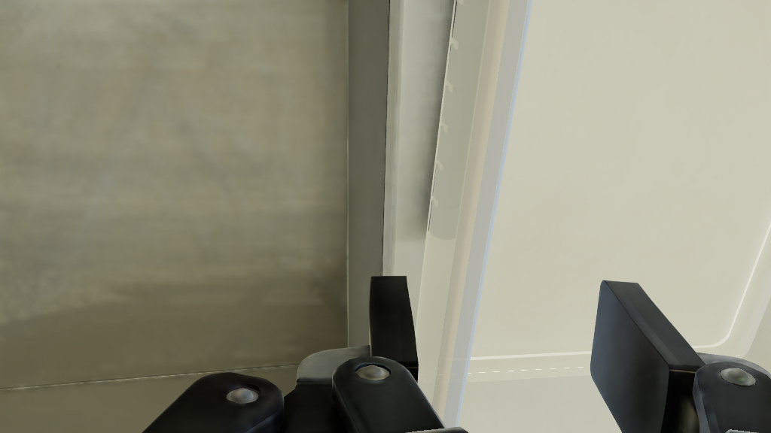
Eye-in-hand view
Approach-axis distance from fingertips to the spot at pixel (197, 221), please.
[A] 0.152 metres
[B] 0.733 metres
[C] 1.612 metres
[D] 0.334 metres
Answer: [D] 0.334 metres
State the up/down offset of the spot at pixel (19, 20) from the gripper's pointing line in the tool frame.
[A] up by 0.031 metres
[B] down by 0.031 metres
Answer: [A] up by 0.031 metres
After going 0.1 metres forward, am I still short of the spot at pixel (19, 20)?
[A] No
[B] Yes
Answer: [B] Yes
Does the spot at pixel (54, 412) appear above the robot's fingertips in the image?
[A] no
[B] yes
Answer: [A] no
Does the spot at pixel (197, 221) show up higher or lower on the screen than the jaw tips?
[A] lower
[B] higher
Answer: [B] higher
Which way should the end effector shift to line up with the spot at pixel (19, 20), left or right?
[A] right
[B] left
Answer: [B] left
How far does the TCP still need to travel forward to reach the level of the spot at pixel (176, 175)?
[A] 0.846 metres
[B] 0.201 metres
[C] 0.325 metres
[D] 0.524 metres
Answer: [C] 0.325 metres
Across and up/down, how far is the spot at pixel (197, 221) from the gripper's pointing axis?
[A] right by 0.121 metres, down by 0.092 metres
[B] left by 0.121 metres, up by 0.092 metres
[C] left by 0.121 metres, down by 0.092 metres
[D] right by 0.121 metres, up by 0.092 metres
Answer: [C] left by 0.121 metres, down by 0.092 metres
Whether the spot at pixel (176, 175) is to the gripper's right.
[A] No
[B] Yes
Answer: [A] No
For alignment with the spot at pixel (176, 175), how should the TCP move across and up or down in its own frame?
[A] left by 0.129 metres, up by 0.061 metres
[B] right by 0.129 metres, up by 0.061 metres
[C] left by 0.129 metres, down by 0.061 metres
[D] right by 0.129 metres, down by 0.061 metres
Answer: [C] left by 0.129 metres, down by 0.061 metres
